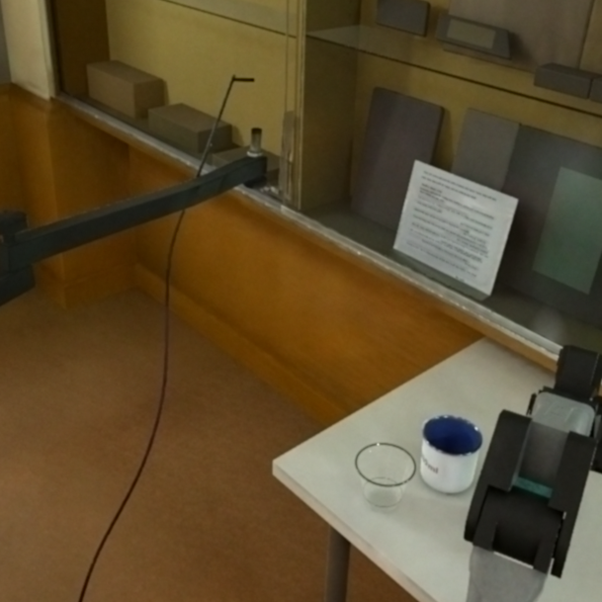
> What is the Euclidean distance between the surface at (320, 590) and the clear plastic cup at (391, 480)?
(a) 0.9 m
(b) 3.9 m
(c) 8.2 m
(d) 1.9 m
(a)
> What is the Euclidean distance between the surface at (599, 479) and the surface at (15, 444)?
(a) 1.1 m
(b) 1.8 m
(b)
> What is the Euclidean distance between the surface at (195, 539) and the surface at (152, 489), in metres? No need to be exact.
0.2 m.
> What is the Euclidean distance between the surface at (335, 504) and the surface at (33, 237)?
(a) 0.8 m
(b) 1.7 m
(a)
